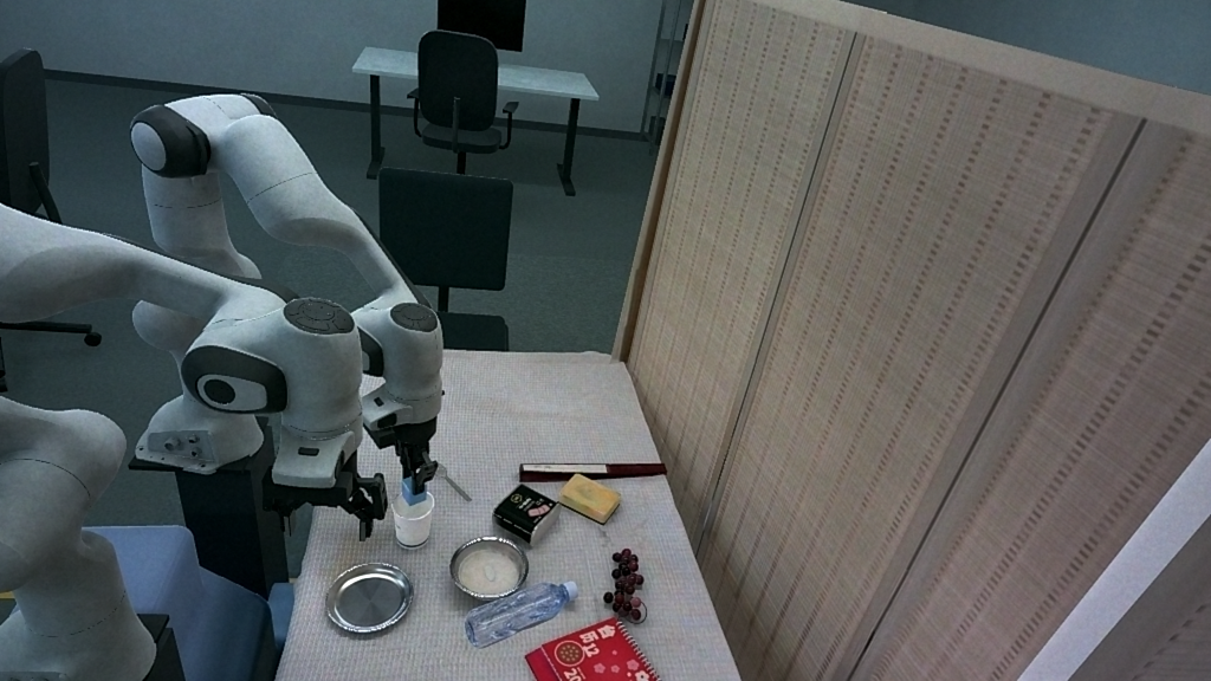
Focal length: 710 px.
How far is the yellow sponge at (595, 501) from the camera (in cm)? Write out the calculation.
True size ≈ 11.4 cm
Edges: (564, 485), (614, 511)
Size in pixels = √((614 - 564)² + (511 - 485)²) = 56 px
Distance = focal length · true size / size in pixels = 710 · 11.4 / 56 = 144.5 cm
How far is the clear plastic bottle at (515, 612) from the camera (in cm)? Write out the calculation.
True size ≈ 17.9 cm
Edges: (466, 634), (567, 590)
Size in pixels = √((567 - 466)² + (634 - 590)²) = 110 px
Distance = focal length · true size / size in pixels = 710 · 17.9 / 110 = 115.5 cm
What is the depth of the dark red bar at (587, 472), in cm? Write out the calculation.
True size ≈ 32.7 cm
Edges: (519, 472), (666, 472)
Size in pixels = 666 - 519 = 147 px
Distance = focal length · true size / size in pixels = 710 · 32.7 / 147 = 157.9 cm
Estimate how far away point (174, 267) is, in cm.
80.0
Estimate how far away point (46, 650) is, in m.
0.917
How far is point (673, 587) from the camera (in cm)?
130.5
